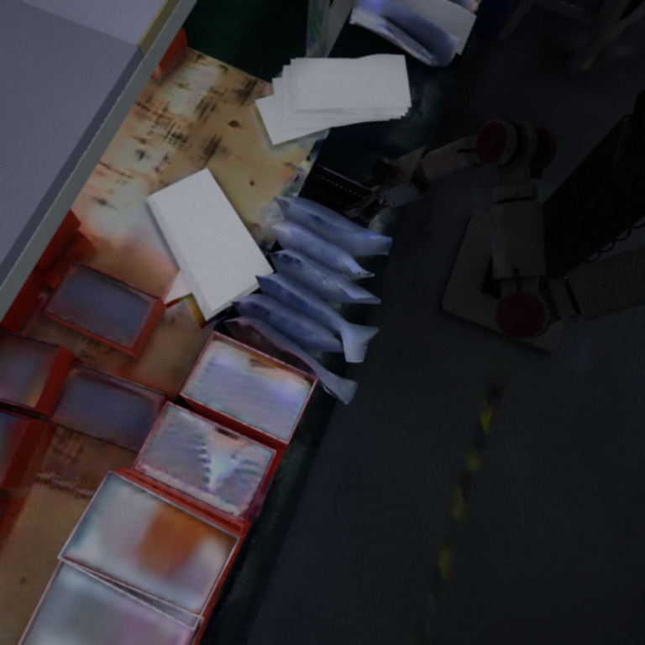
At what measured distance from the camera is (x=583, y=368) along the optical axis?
1904 mm

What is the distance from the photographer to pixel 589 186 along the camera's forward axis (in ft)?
4.253

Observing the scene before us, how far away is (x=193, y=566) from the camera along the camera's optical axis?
2.143ft

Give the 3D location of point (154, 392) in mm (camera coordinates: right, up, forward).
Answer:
(-298, -125, 986)

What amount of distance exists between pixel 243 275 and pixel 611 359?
1451 millimetres

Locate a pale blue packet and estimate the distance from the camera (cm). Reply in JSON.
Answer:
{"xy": [326, 249], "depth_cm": 102.7}

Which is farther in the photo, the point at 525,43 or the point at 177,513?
the point at 525,43

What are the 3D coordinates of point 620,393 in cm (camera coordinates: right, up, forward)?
(101.5, -24.2, 188.8)

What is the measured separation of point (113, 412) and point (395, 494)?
105.3 cm

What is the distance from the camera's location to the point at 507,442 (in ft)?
5.935

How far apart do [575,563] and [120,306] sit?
1559 millimetres

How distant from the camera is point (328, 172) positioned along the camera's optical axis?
1091 mm

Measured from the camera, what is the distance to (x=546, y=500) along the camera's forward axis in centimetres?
176.4

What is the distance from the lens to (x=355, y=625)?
5.303ft

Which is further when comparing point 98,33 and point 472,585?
point 472,585

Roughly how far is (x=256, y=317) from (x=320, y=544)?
0.967 meters

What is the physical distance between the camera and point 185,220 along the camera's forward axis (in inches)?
43.44

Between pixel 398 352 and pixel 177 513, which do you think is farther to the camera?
pixel 398 352
